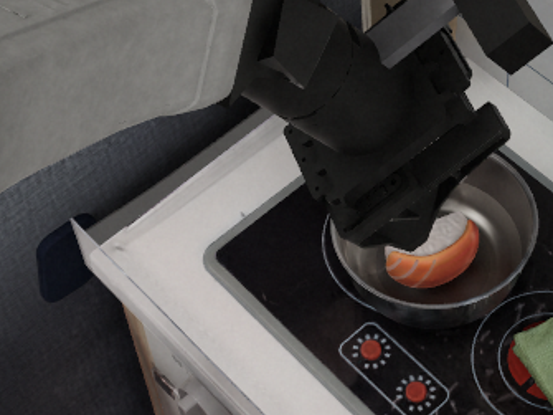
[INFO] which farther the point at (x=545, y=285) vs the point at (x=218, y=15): point at (x=545, y=285)
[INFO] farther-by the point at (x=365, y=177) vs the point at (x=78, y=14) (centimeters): 23.1
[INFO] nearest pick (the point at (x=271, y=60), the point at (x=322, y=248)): point at (x=271, y=60)
